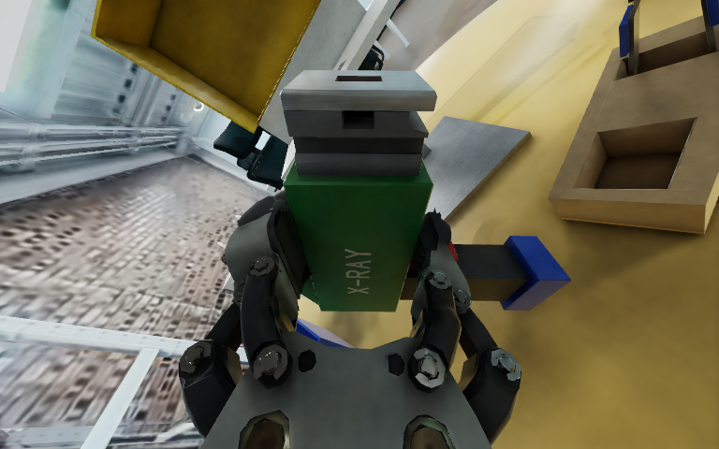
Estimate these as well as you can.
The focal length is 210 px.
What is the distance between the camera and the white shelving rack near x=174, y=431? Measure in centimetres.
Approximately 106.4 cm.
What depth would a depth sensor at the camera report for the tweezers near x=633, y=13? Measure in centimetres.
Approximately 14.1 cm.
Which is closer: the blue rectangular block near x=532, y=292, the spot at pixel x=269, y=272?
The spot at pixel x=269, y=272.
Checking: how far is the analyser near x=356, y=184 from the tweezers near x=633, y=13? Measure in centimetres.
Approximately 23.2 cm.
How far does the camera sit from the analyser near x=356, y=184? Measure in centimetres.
Approximately 8.3 cm.
